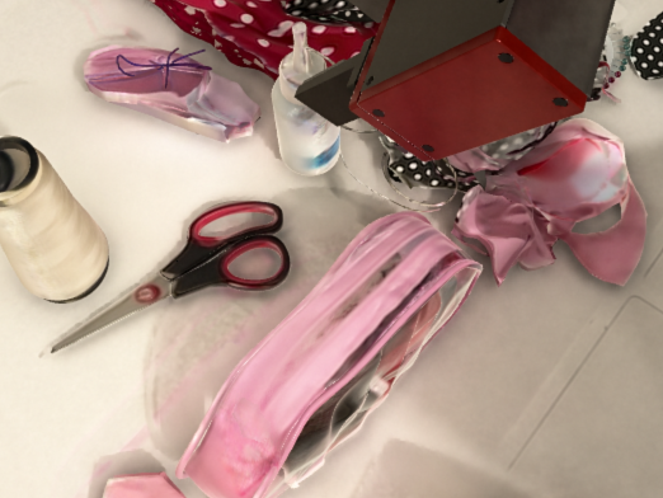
quick check: the pink fabric scrap @ column 548, row 184 or the pink trimmed clear pouch @ column 324, row 384 closer to cam? pink trimmed clear pouch
For this image, determine the depth of the cream thread cone @ column 70, row 248. (Unit: centimetres) Digits only. 45.8
i need the depth for the point at column 621, row 122
(Unit: centimetres) Digits only. 54.6
What distance separates the pink trimmed clear pouch @ column 324, row 384 from the cream thread cone @ column 70, row 248? (Unit: centimetres) Digits only. 16.5
For this image, determine the depth of the point at column 559, row 150. (Unit: centimetres) Digits only. 53.2
